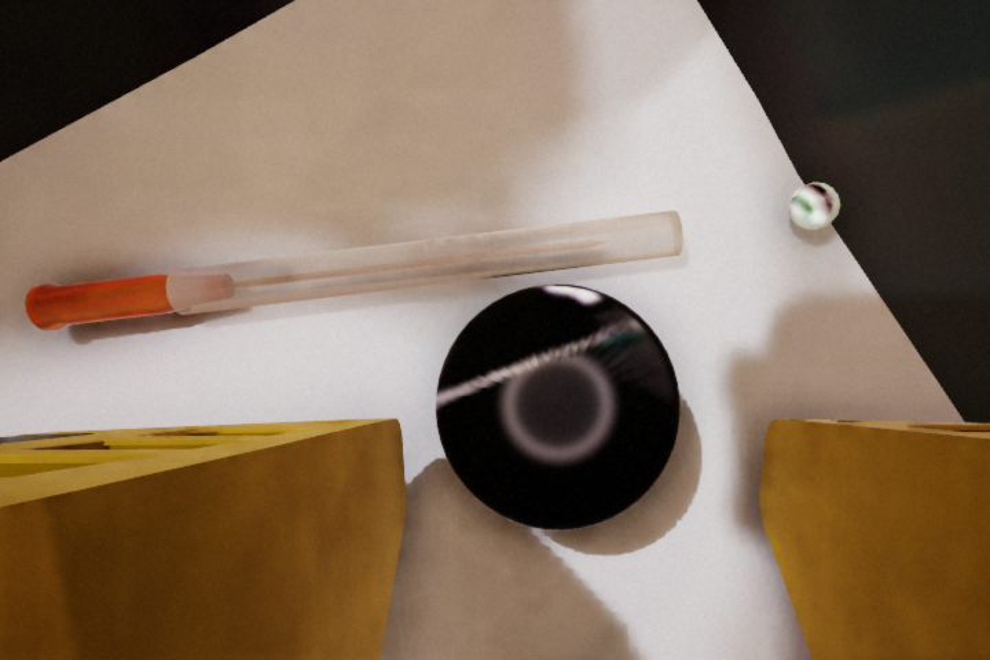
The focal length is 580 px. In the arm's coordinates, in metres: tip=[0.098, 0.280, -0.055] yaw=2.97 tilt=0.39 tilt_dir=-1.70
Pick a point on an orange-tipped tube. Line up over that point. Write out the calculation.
Orange-tipped tube: pixel (72, 303)
Spot straight below the gripper: (578, 446)
Gap right in the image ≈ -0.076 m
Gap up in the image ≈ 0.021 m
Image right, in the arm's axes = (cos(yaw), sin(yaw)) = (cos(2.97), sin(2.97)) = (-0.985, 0.171)
Image up, in the arm's axes = (-sin(yaw), cos(yaw)) = (-0.171, -0.985)
Move = gap right × image right + gap up × image up = -0.076 × (-0.985, 0.171) + 0.021 × (-0.171, -0.985) = (0.071, -0.034) m
Target = tip + move = (0.098, 0.280) + (0.071, -0.034) = (0.169, 0.246) m
Distance to move = √(0.071² + (-0.034)²) = 0.079 m
Already lined up (within 0.02 m)? 0.079 ≥ 0.02, so no
